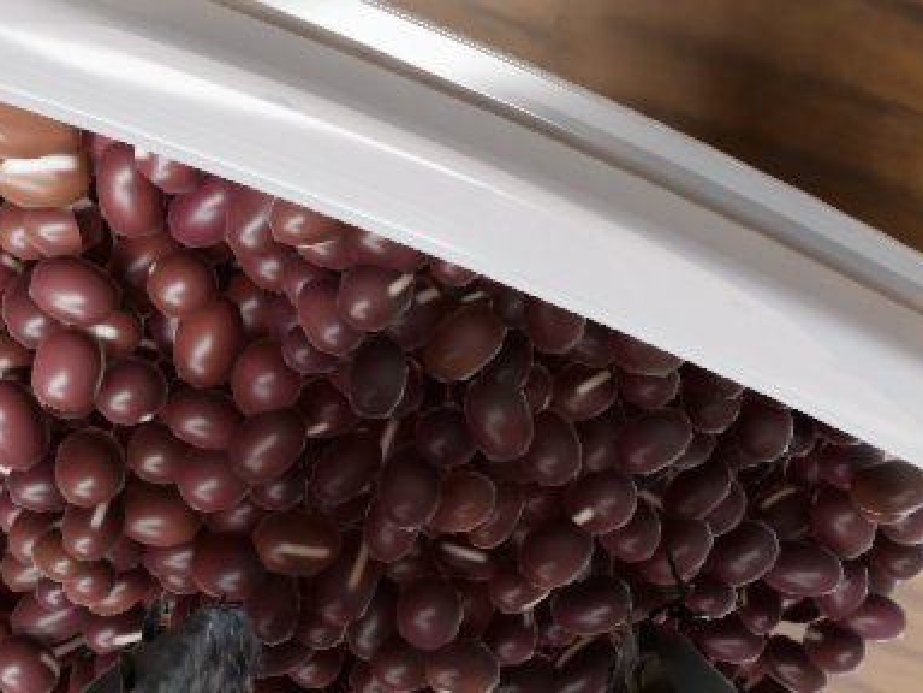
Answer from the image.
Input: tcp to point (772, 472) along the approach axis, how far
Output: Around 2.8 cm forward.
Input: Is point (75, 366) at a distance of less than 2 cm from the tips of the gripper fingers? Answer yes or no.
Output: no
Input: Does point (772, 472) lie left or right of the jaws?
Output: That's right.
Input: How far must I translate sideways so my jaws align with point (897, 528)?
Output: 5.1 cm right.
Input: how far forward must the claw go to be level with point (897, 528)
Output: 1.8 cm more.
